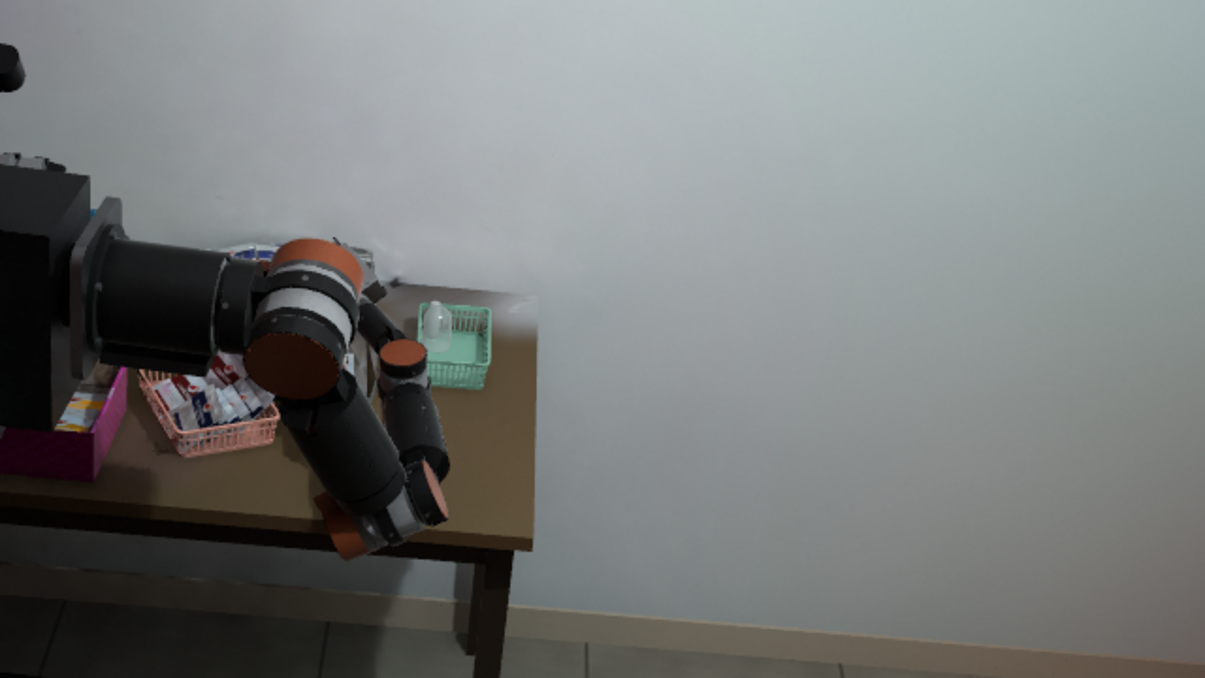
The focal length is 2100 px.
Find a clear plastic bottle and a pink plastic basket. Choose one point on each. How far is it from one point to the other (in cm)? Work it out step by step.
Clear plastic bottle: pixel (437, 324), depth ≈ 345.5 cm
Pink plastic basket: pixel (262, 426), depth ≈ 322.5 cm
Difference in the image plane ≈ 29.7 cm
Depth difference = 345.5 − 322.5 = 23.0 cm
Total distance = √(difference in the image plane² + depth difference²) = √(29.7² + 23.0²) = 37.6 cm
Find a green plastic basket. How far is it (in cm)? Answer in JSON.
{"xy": [471, 351], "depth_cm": 350.5}
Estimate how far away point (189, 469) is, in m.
3.10
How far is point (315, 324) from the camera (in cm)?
257.4
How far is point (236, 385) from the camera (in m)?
3.24
